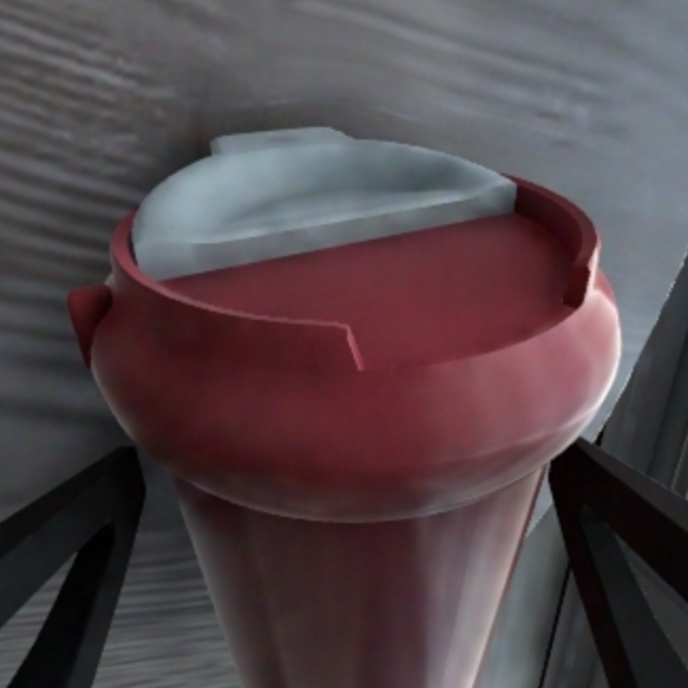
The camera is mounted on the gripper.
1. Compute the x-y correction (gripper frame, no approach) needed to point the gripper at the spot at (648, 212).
10.1 cm right; 2.9 cm up.
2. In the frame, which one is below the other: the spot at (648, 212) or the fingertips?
The fingertips.
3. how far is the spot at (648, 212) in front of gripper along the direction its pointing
Approx. 8.2 cm.
